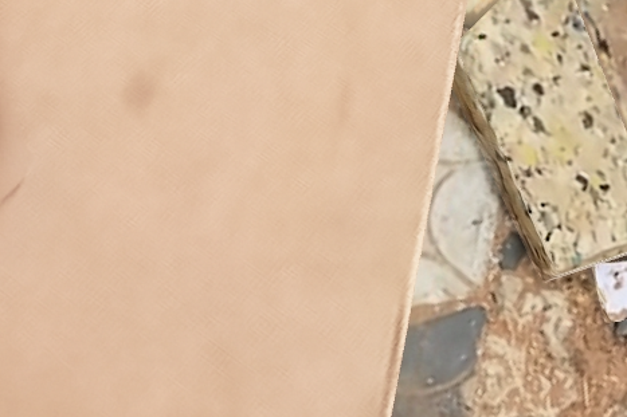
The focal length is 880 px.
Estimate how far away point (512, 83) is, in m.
0.792
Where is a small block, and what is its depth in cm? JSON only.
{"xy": [619, 302], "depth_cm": 80.2}
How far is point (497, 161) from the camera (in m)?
0.810
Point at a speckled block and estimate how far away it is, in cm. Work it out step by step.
Position in the image: (561, 215)
Edges: (497, 2), (599, 263)
Size in pixels = √((599 − 497)² + (263 − 2)²) = 280 px
Physical size ≈ 25.2 cm
Depth = focal length × physical size ÷ size in pixels = 880 × 25.2 ÷ 280 = 79.2 cm
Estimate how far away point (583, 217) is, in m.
0.760
